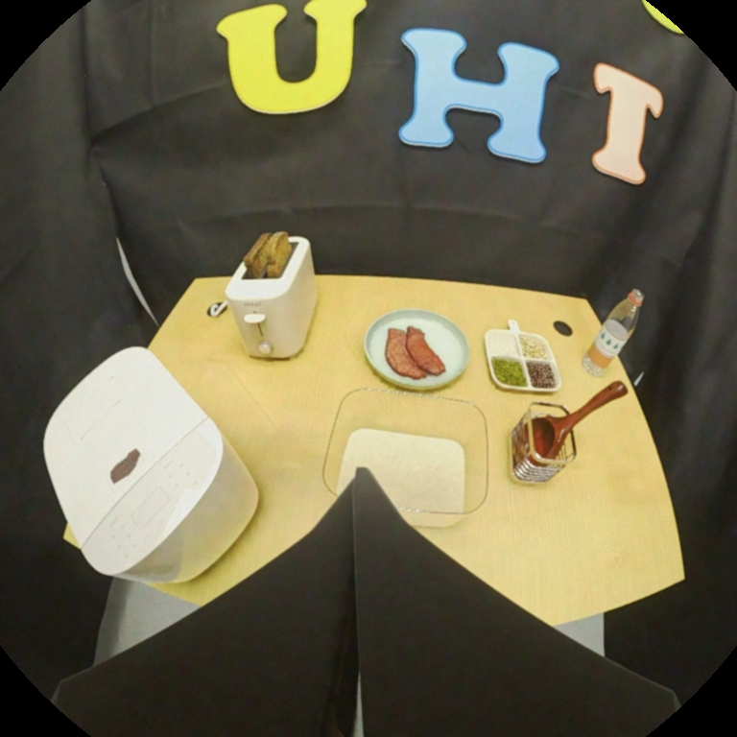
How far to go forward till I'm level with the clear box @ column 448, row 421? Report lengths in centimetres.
35.2 centimetres
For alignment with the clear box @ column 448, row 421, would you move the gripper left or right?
Right
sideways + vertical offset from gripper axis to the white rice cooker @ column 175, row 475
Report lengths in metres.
Left by 0.197 metres; down by 0.134 metres
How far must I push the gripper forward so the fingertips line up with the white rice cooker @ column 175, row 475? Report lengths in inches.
6.3 inches
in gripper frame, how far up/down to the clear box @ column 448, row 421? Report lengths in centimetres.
Down by 16.4 centimetres
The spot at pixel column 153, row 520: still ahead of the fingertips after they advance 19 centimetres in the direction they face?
No
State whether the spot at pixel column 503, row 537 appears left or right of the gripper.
Right
